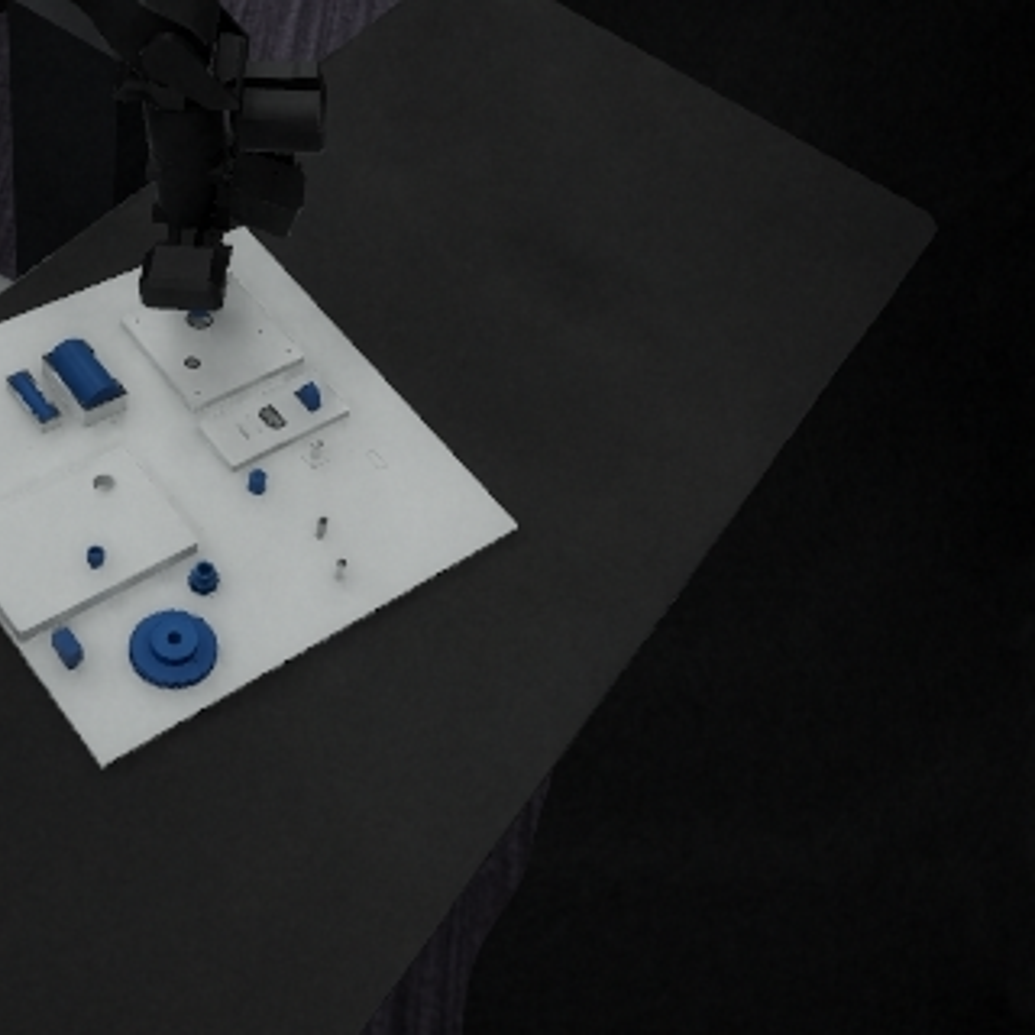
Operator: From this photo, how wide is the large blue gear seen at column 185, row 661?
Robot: 6.1 cm
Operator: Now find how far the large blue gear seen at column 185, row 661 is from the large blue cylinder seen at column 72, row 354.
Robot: 27.9 cm
